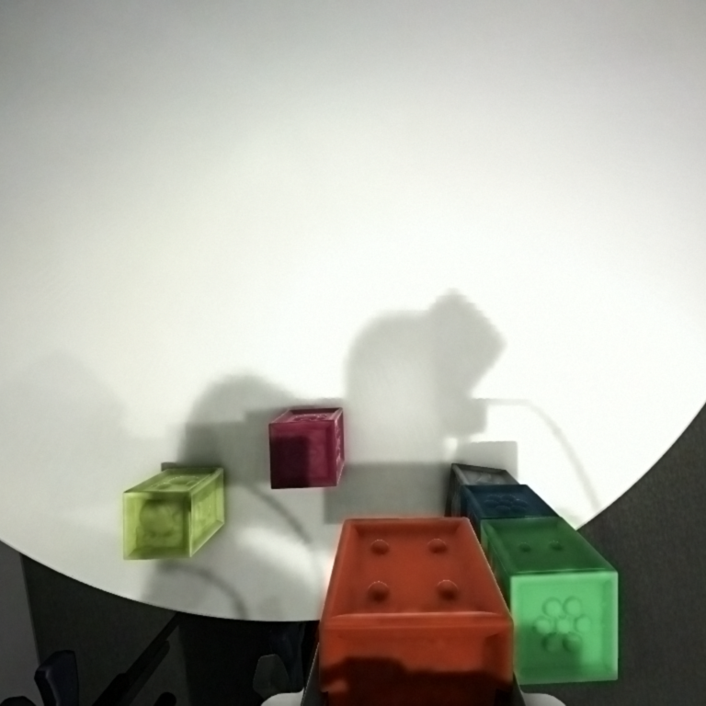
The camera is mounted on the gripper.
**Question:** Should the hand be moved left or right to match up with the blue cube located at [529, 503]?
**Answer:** right

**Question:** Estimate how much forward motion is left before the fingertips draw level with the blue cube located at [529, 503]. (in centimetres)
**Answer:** 11.8 centimetres

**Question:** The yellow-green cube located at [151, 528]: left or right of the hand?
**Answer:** left

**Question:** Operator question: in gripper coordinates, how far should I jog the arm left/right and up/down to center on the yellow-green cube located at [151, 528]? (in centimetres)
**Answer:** 20.1 centimetres left and 3.7 centimetres down

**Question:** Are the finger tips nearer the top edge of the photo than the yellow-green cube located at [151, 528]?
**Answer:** no

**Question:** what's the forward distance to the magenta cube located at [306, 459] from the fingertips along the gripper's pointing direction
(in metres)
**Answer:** 0.145 metres

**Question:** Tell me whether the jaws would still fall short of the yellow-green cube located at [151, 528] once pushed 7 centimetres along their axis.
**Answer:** yes

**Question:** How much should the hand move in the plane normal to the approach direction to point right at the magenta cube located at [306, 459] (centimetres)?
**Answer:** 7.7 centimetres left and 1.8 centimetres up

